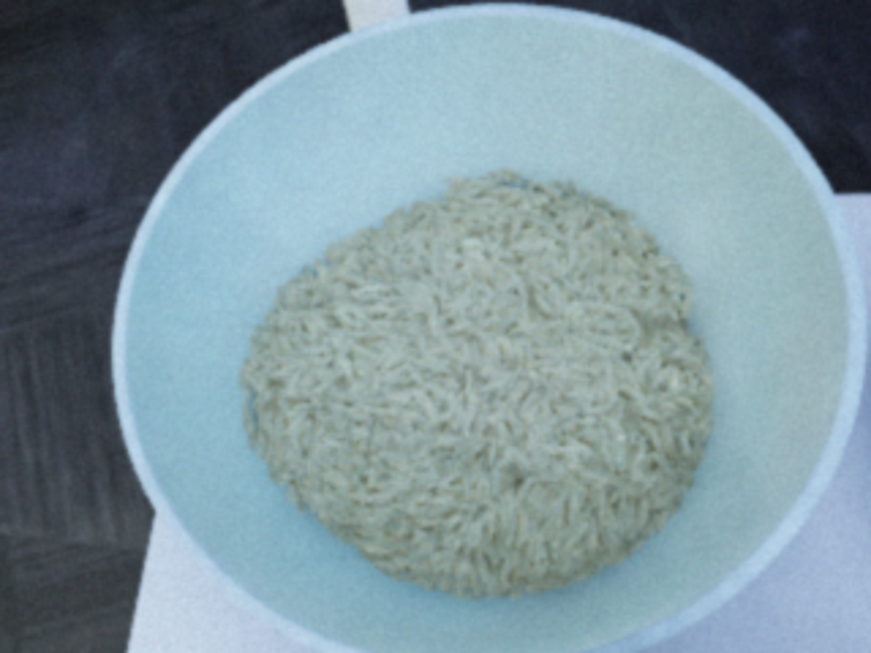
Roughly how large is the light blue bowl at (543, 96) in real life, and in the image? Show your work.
Actual span ≈ 15.1 cm
Edges: (155, 511), (824, 176)
Span in pixels = √((824 − 155)² + (511 − 176)²) = 748 px
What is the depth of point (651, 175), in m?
0.23
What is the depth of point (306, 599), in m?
0.21
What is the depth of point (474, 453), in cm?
23.7
